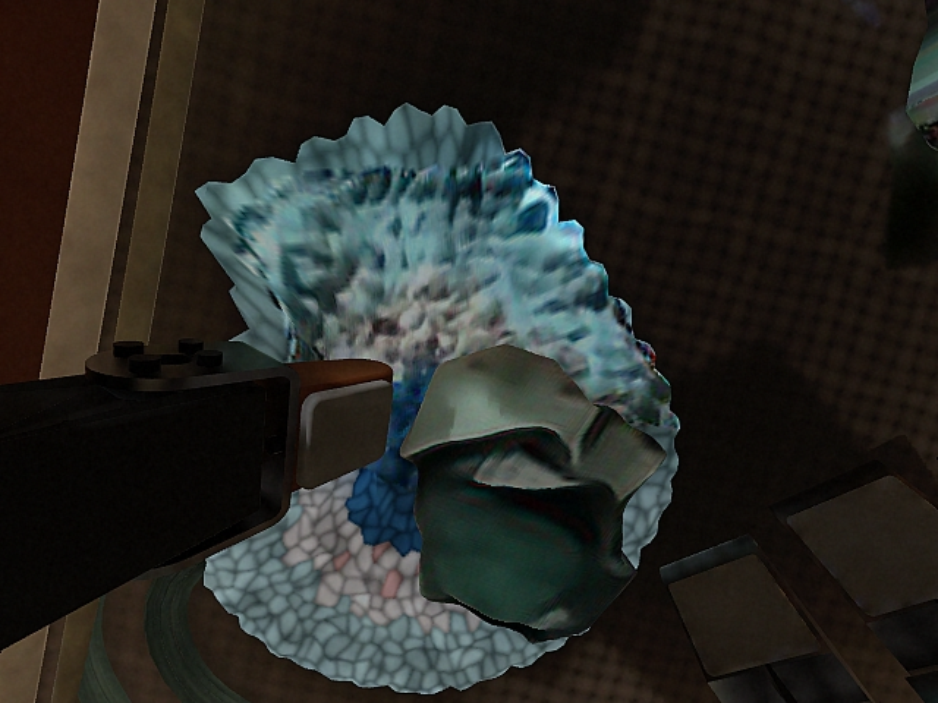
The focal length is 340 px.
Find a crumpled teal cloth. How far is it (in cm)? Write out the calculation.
Position in the image: (481, 428)
Edge pixels: (475, 614), (573, 380)
Size in the image = sqrt((573 - 475)^2 + (614 - 380)^2) = 254 px
True size: about 8.9 cm
Depth = focal length * true size / size in the image = 340 * 8.9 / 254 = 11.9 cm
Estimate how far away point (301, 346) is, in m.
0.13
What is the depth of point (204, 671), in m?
0.14
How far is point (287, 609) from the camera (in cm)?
13.2
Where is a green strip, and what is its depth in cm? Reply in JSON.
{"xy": [101, 686], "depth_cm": 13.7}
